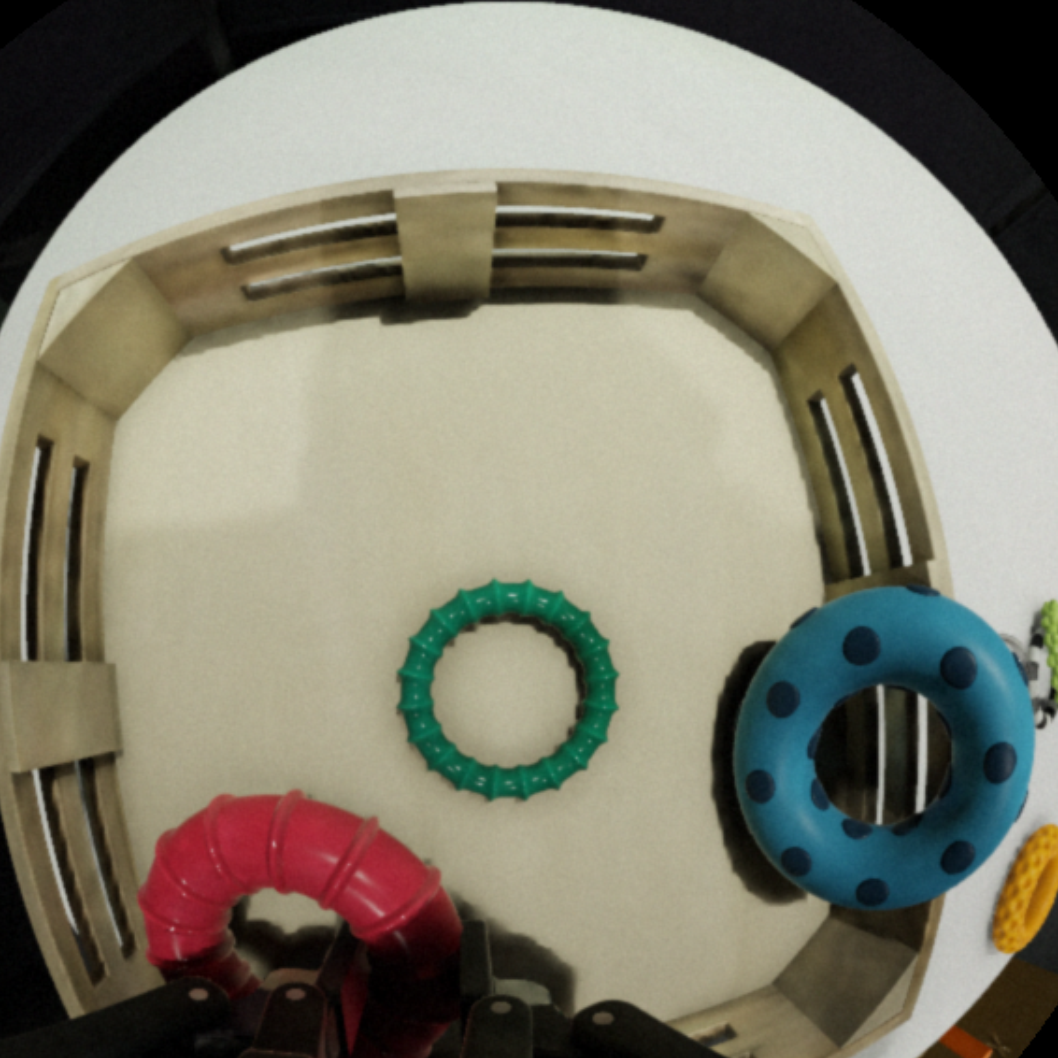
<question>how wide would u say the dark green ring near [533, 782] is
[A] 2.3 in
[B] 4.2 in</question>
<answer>[A]</answer>
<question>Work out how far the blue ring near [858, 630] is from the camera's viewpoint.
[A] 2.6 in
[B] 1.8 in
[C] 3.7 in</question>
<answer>[C]</answer>
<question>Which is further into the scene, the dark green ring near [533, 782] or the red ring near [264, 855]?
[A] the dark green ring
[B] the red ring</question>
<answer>[A]</answer>
